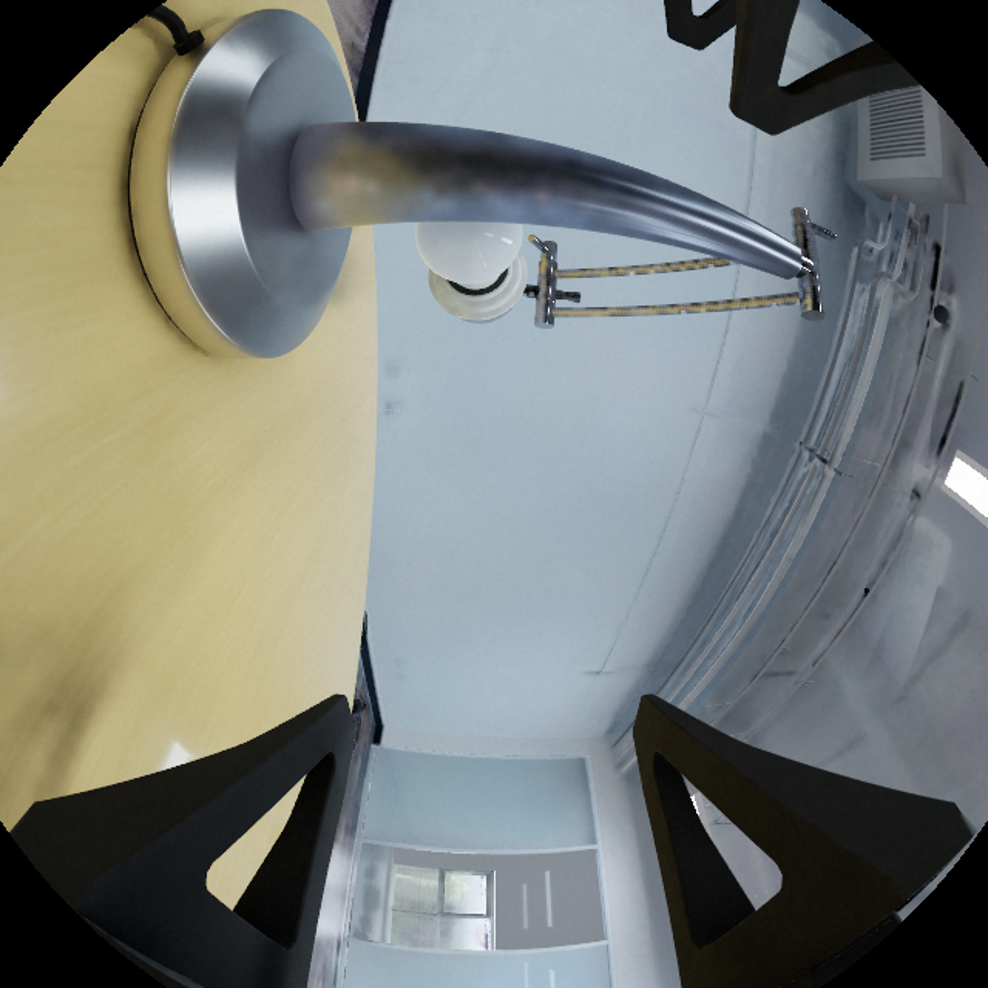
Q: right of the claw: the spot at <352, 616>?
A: no
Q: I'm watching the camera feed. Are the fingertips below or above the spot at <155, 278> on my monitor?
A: In the 2D image, the fingertips are below the spot at <155, 278>.
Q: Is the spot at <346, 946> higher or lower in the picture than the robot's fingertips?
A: In the picture, the spot at <346, 946> appears lower than the robot's fingertips.
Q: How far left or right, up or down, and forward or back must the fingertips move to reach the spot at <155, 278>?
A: Head 97 millimetres to the left, 115 millimetres up and 17 millimetres forward.
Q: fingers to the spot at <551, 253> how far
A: 253 millimetres, roughly.
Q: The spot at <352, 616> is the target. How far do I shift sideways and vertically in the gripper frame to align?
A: The alignment correction needed for the spot at <352, 616> in the end effector's frame is 140 millimetres to the left and 133 millimetres down.
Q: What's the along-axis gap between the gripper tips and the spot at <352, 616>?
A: About 266 millimetres, forward only.
